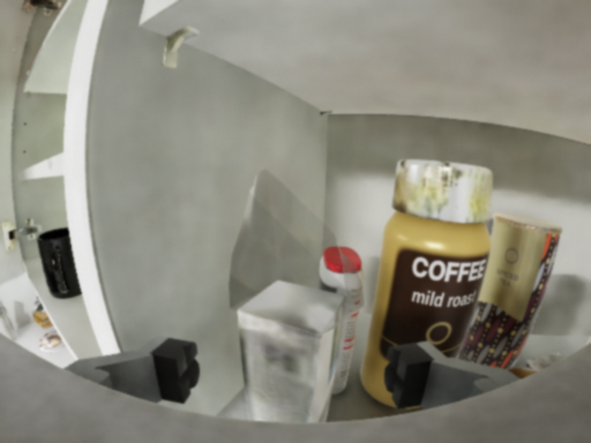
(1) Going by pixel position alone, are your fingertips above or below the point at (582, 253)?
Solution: Below
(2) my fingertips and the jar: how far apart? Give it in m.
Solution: 0.105 m
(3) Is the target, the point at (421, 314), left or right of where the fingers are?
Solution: Right
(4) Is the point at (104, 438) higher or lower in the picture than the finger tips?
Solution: Lower
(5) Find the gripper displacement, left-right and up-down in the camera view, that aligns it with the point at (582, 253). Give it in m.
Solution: Right by 0.344 m and up by 0.014 m
